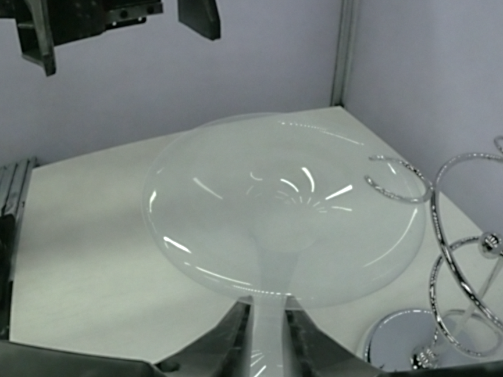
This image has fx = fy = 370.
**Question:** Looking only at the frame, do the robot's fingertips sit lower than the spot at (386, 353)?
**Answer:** no

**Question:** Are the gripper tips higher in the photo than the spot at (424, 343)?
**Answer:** yes

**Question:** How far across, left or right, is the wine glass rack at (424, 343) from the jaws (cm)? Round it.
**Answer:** right by 17

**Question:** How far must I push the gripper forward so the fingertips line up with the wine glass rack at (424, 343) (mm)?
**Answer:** 92

